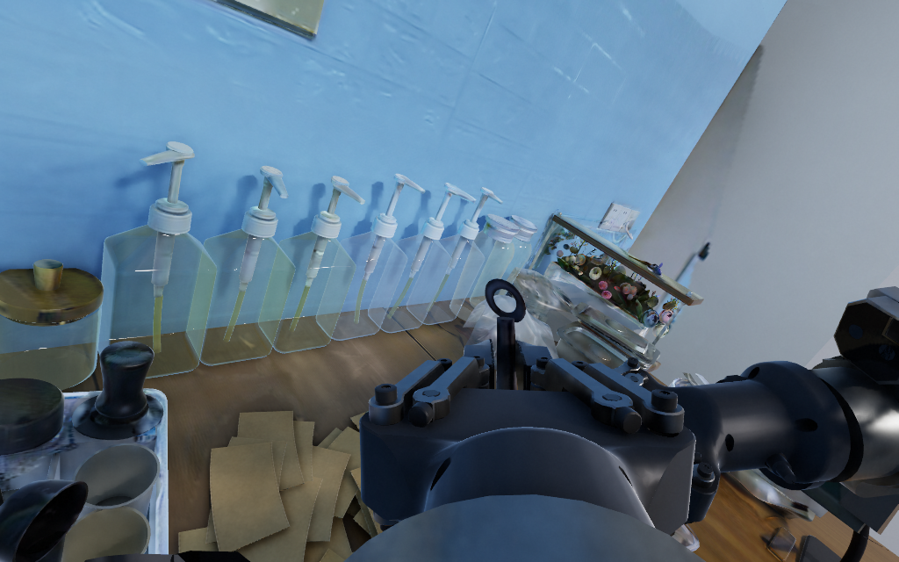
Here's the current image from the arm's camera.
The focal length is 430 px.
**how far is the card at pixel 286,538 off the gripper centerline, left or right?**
Left by 0.194 metres

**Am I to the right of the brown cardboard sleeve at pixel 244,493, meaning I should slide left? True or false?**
True

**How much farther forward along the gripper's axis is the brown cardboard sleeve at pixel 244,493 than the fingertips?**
0.152 metres

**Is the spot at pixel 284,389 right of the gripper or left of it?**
Left

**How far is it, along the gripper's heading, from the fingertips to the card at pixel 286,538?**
0.128 metres

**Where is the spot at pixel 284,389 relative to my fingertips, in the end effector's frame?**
Left by 0.276 metres; down by 0.165 metres; forward by 0.312 metres

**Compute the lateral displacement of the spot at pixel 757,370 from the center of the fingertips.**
Right by 0.160 metres

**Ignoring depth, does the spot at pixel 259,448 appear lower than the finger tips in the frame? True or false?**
True

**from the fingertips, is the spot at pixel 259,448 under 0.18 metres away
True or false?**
False

